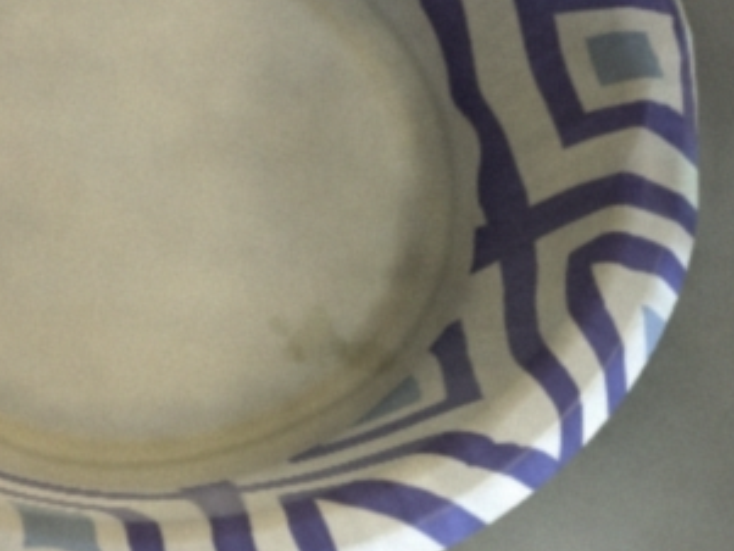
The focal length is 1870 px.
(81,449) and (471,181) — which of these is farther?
(471,181)

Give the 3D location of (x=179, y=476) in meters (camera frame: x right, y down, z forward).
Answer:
(-0.025, 0.027, 0.253)

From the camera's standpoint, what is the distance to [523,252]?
0.848 feet

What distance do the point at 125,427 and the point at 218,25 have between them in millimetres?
66

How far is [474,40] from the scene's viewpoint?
279 mm

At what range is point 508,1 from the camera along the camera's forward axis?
27.3cm

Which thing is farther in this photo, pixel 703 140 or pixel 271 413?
pixel 703 140

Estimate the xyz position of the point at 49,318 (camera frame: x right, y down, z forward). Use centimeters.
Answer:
(-4.4, 0.6, 26.1)

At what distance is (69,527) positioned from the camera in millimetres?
214

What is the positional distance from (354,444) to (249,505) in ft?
0.083

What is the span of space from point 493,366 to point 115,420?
54mm

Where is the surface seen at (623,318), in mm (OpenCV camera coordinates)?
(32, 5, 235)

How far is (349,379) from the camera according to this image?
0.264 m

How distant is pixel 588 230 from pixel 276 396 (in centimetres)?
5.0

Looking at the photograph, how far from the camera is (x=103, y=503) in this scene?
233 millimetres

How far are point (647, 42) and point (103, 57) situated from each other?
3.21 inches

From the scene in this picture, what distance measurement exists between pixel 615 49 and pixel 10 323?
91 mm

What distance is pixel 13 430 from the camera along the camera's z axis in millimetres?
255

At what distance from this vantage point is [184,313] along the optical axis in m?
0.264

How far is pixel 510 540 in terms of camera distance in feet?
0.852

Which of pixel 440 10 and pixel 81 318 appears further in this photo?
pixel 440 10
